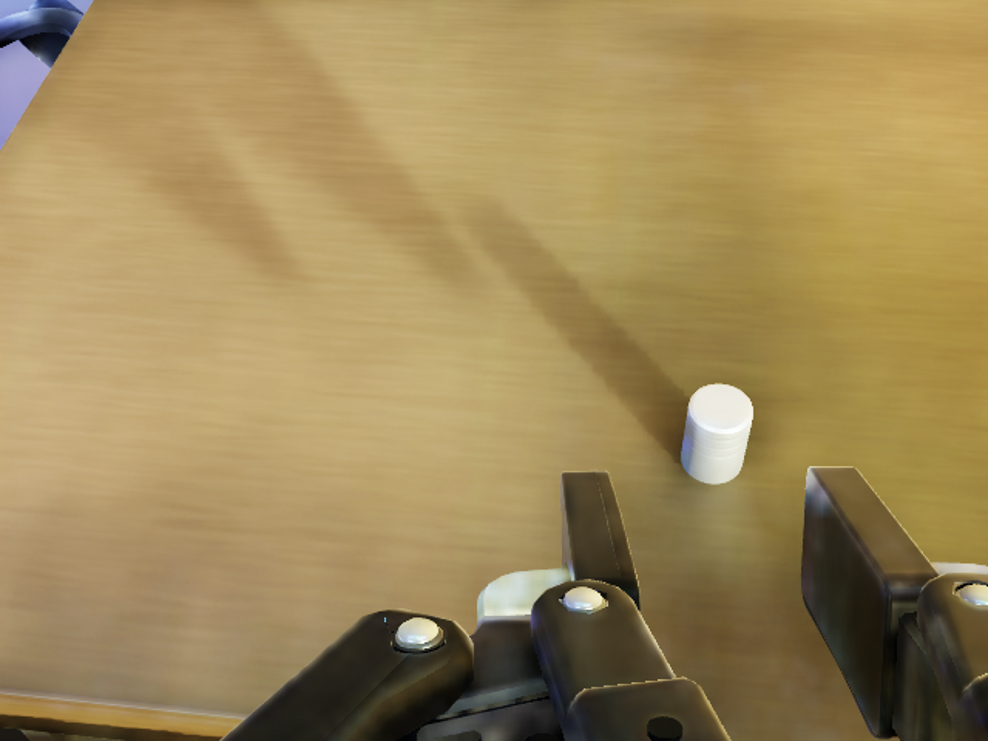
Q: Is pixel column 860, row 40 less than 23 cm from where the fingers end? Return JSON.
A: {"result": true}
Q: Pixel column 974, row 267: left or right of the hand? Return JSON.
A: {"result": "right"}
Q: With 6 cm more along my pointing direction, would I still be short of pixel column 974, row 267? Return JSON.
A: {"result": true}
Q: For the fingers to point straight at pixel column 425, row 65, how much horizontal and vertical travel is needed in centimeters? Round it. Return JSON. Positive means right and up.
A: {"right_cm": -5, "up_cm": 6}
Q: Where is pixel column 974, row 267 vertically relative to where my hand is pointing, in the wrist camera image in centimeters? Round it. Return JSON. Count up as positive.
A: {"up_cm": 2}
